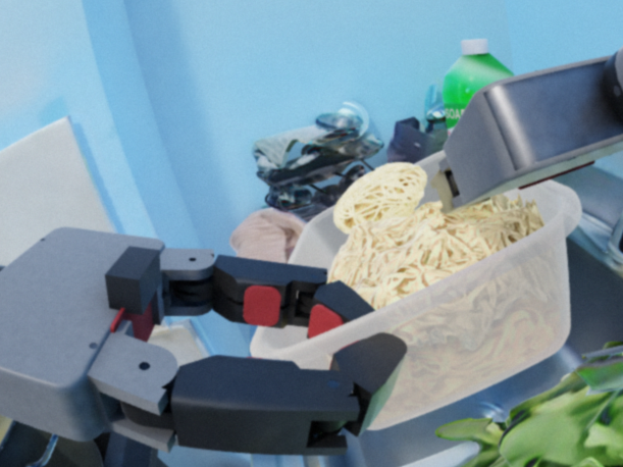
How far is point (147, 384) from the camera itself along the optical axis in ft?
0.496

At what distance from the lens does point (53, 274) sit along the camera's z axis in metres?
0.211

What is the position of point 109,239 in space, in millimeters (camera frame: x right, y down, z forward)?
(-169, 5, 276)

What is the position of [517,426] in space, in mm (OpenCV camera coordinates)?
(112, 109, 161)

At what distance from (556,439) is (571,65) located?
194 millimetres

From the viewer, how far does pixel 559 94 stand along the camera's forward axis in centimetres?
13.3

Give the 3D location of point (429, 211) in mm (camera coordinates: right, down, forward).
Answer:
(119, -22, 355)

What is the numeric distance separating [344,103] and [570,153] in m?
0.619

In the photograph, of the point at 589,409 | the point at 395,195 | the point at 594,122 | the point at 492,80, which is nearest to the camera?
the point at 594,122

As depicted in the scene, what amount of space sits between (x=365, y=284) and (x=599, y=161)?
1.581ft

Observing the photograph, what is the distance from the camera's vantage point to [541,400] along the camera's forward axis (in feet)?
0.608

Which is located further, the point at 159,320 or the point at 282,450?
the point at 159,320

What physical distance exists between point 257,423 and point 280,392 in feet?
0.064

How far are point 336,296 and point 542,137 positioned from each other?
0.567 feet

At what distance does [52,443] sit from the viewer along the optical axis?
1.305 ft

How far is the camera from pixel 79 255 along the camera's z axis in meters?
0.242

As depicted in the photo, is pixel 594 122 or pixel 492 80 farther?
pixel 492 80

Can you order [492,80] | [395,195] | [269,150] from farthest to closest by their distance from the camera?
1. [269,150]
2. [492,80]
3. [395,195]

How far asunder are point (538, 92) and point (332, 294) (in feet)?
0.614

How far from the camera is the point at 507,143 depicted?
0.142 m

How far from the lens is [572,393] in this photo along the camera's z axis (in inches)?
7.29

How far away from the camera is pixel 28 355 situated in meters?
0.142
